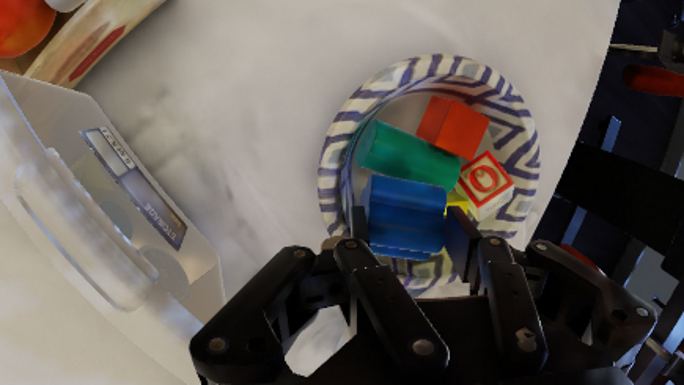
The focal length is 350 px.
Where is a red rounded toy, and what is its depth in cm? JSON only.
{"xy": [16, 18], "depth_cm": 10.4}
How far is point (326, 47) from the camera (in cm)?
19.6
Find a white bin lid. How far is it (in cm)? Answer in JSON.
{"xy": [35, 318], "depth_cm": 10.2}
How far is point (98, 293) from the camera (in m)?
0.098
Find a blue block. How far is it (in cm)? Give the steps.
Location: (414, 209)
Endpoints: (396, 257), (407, 180)
Size in the image = √((407 - 396)² + (257 - 180)²) = 78 px
True size ≈ 4.2 cm
Distance from the camera = focal length × true size / size in the image = 350 × 4.2 / 78 = 18.8 cm
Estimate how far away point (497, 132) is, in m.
0.221
